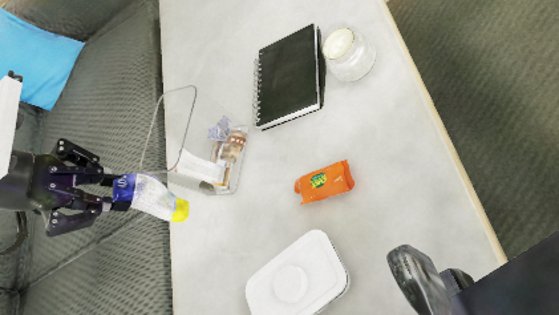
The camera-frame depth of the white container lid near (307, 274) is 69.0 centimeters.
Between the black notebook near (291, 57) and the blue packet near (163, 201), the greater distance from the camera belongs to the black notebook.
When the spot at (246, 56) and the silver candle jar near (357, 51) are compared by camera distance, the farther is the spot at (246, 56).
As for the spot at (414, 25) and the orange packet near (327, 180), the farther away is the spot at (414, 25).
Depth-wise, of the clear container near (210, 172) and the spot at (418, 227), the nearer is the spot at (418, 227).
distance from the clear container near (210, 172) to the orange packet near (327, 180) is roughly 21.1 centimeters
